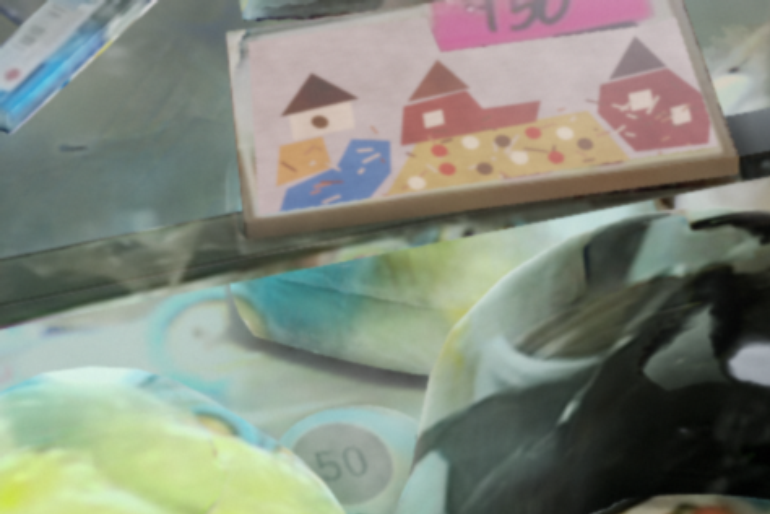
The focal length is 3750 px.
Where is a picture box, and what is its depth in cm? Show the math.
Pixel: (299, 116)
Edges: (235, 134), (708, 72)
Size in pixels = sqrt((708 - 235)**2 + (134 - 72)**2) = 477 px
True size ~ 12.5 cm
Distance = focal length * true size / size in pixels = 3750 * 12.5 / 477 = 98.3 cm
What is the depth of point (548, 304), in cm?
118.8
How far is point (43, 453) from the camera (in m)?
1.232
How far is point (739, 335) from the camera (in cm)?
112.2
